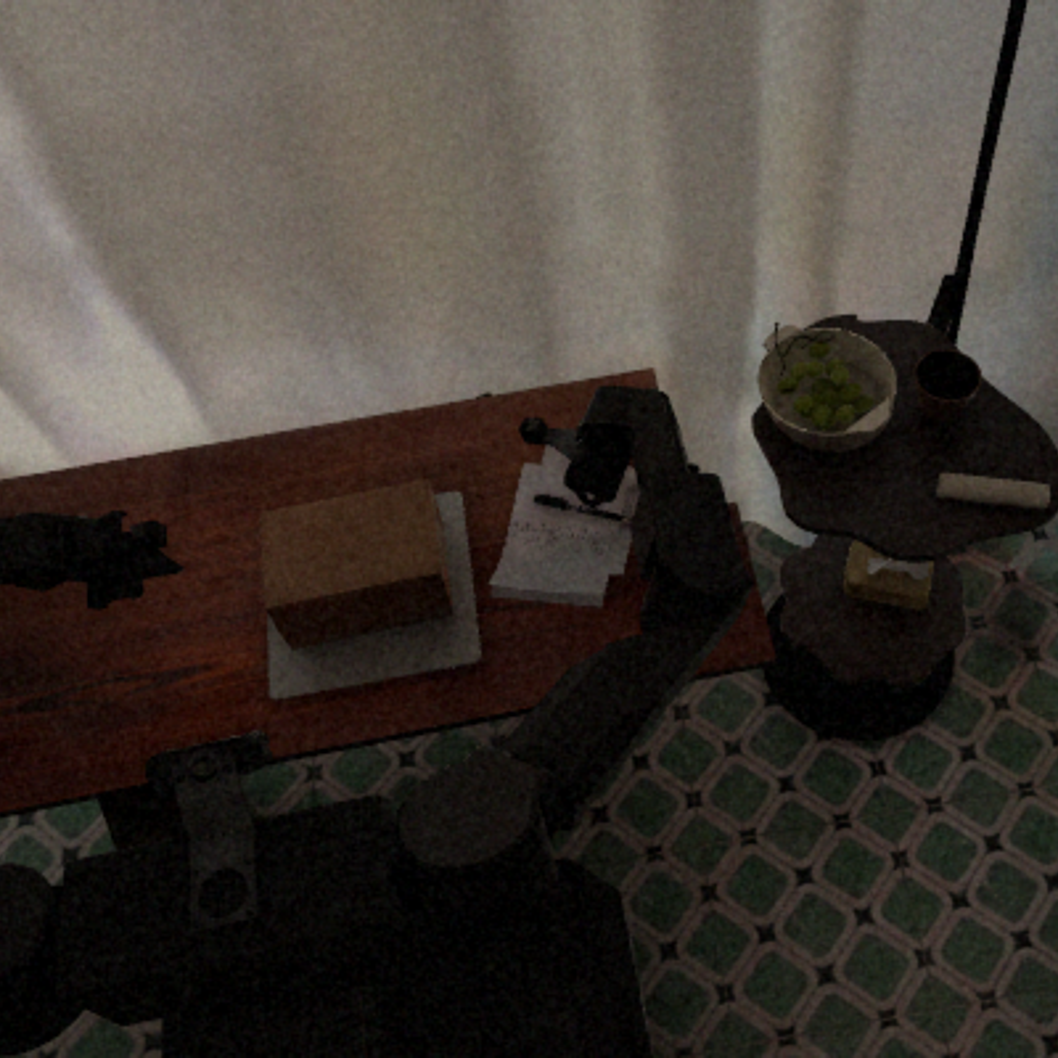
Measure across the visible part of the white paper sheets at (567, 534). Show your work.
Physical size ≈ 17.0 cm
Endpoints: (511, 518), (629, 552)
Apparent size = sqrt((629 - 511)^2 + (552 - 518)^2) = 123 px
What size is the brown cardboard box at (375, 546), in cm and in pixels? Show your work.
Physical size ≈ 22.0 cm
Endpoints: (262, 570), (444, 532)
Apparent size = sqrt((444 - 262)^2 + (570 - 532)^2) = 186 px
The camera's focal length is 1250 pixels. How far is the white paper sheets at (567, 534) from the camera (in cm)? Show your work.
Depth = focal length * physical size / apparent size = 1250 * 17.0 / 123 = 172.8 cm
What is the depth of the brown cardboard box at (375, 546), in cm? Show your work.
Depth = focal length * physical size / apparent size = 1250 * 22.0 / 186 = 147.8 cm
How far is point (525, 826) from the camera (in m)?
1.030
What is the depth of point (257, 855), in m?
1.027
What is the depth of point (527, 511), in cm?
170.0
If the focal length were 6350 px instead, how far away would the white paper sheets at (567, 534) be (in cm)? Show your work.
Depth = focal length * physical size / apparent size = 6350 * 17.0 / 123 = 877.6 cm
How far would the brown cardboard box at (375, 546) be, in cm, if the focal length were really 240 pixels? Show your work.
Depth = focal length * physical size / apparent size = 240 * 22.0 / 186 = 28.4 cm
